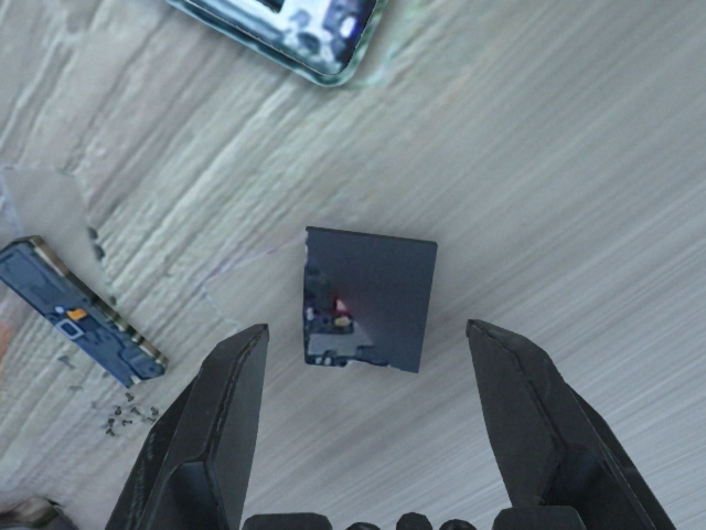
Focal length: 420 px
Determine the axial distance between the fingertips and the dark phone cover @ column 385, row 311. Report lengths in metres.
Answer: about 0.023 metres
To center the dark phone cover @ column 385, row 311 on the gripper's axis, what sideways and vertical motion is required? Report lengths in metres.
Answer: right: 0.008 metres / down: 0.011 metres
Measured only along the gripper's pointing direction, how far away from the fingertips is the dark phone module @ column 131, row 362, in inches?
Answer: about 0.9 inches
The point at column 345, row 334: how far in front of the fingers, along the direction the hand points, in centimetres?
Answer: about 2.3 centimetres
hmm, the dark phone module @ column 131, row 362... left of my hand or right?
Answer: left
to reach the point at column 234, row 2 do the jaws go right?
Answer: no
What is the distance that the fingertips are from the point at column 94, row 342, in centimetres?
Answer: about 10.2 centimetres
